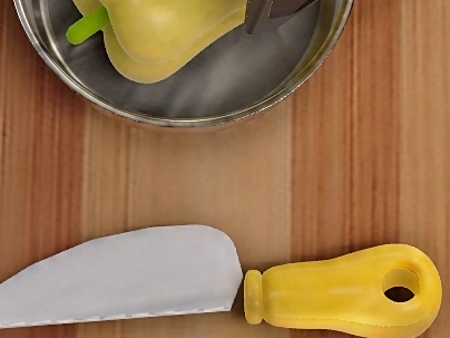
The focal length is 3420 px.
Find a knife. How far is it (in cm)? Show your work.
Pixel: (72, 292)
Edge pixels: (1, 283), (240, 265)
Span in the image = sqrt((240 - 1)**2 + (283 - 265)**2) = 240 px
True span ~ 6.8 cm
Distance from the camera = focal length * true span / span in the image = 3420 * 6.8 / 240 = 96.9 cm
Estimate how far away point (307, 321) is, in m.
0.955
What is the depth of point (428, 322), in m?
0.953
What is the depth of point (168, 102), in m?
0.986
